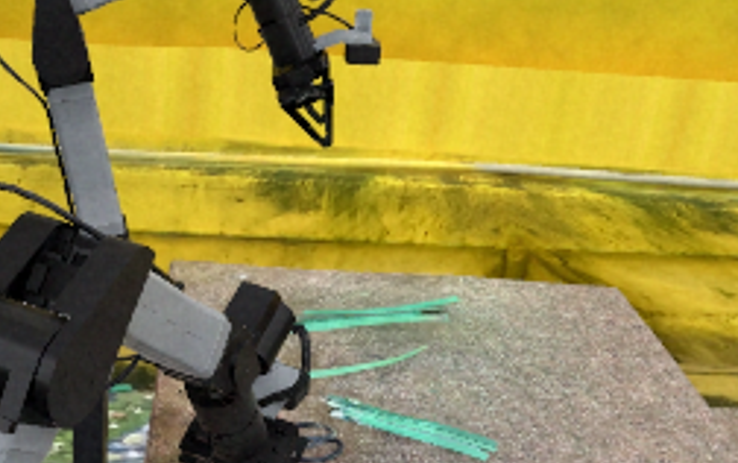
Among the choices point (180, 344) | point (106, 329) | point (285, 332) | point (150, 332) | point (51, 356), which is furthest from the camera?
point (285, 332)

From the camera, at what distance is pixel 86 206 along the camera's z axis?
124.7cm

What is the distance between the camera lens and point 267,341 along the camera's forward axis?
0.93m

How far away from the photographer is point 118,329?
633mm

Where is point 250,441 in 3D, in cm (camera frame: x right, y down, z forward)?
(-10.9, 19.3, 94.1)

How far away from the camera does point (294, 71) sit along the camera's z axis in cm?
122.2

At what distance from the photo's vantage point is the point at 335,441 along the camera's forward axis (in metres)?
1.20

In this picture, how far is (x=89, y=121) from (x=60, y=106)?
1.50 inches

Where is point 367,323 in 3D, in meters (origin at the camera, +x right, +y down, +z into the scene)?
(-0.003, 0.133, 1.496)

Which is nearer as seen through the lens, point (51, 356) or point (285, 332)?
point (51, 356)

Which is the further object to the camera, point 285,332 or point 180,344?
point 285,332

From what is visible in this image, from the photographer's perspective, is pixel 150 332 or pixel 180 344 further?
pixel 180 344

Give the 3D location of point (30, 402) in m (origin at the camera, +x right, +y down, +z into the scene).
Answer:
(-0.196, 0.099, 0.584)

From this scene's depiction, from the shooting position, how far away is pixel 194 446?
975 mm

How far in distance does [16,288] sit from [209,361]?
0.615ft

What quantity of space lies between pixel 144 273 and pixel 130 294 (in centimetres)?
1.8

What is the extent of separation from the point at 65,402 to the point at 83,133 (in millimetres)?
672

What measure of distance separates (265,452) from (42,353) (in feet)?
1.37

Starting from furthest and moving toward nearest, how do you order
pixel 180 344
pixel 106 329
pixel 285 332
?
pixel 285 332
pixel 180 344
pixel 106 329

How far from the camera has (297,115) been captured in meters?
1.24

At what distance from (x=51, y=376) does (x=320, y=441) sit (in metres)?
0.65

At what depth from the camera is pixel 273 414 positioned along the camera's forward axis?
981mm

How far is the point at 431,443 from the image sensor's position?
4.035 feet
